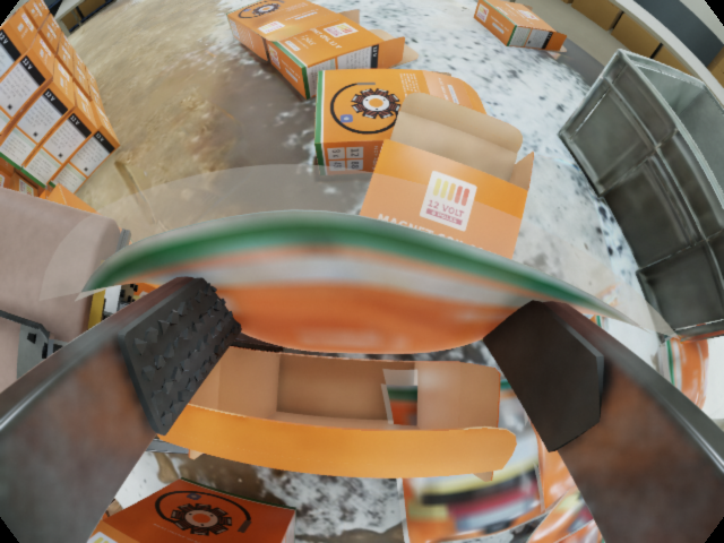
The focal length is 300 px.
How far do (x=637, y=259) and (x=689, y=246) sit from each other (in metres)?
0.08

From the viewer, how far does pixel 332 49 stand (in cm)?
26.6

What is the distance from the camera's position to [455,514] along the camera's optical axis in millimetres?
150

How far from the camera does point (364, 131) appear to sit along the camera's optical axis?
227 mm

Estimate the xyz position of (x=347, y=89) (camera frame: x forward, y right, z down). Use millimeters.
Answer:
(243, -13, -168)

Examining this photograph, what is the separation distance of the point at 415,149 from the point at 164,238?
0.17 m

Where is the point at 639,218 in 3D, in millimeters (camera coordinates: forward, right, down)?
(229, 307, -58)

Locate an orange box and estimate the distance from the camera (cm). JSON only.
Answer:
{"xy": [88, 153], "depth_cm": 25.1}

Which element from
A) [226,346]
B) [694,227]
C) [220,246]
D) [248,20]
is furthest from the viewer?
[248,20]

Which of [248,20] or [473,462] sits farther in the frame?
[248,20]

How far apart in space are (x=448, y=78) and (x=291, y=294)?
297mm

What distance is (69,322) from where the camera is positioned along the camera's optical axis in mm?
82

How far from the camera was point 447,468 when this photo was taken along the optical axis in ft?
0.22

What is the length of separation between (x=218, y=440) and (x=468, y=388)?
9.0 cm

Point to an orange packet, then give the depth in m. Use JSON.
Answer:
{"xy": [376, 272], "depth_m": 0.072}

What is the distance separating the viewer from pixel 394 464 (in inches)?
2.53

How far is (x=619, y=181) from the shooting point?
235 millimetres

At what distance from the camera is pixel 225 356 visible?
123mm

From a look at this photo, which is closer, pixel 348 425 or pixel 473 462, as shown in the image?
pixel 473 462
